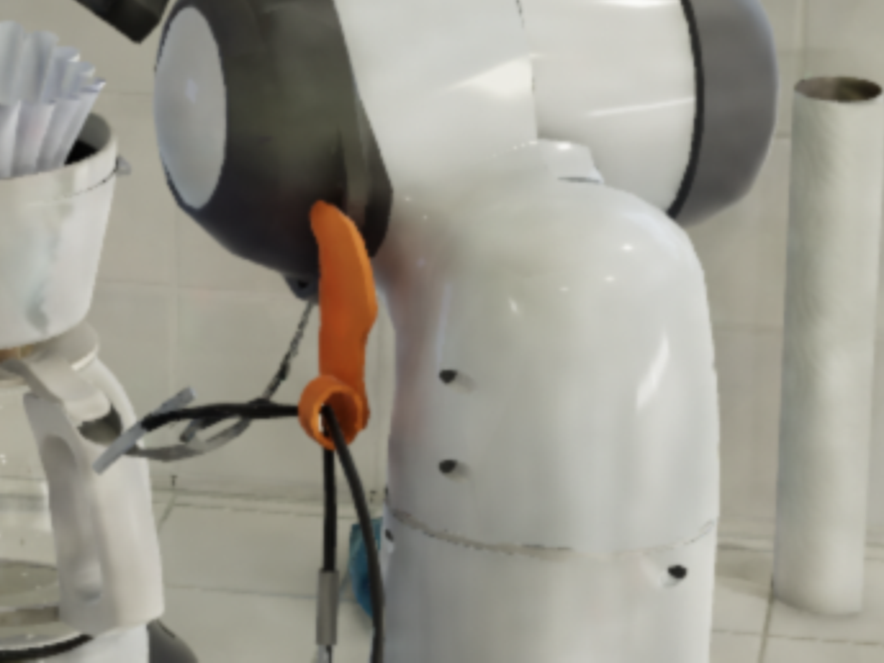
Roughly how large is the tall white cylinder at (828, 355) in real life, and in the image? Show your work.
Physical span ≈ 28.2 cm
Endpoints: (818, 611), (840, 77)
Span in pixels = √((840 − 818)² + (611 − 77)²) = 534 px
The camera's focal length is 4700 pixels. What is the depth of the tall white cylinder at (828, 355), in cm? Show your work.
Depth = focal length × physical span / span in pixels = 4700 × 28.2 / 534 = 248.2 cm
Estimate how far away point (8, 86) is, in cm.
233.2
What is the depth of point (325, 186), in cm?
154.1
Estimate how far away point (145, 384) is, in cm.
263.6
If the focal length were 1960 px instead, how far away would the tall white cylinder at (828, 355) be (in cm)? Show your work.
Depth = focal length × physical span / span in pixels = 1960 × 28.2 / 534 = 103.5 cm
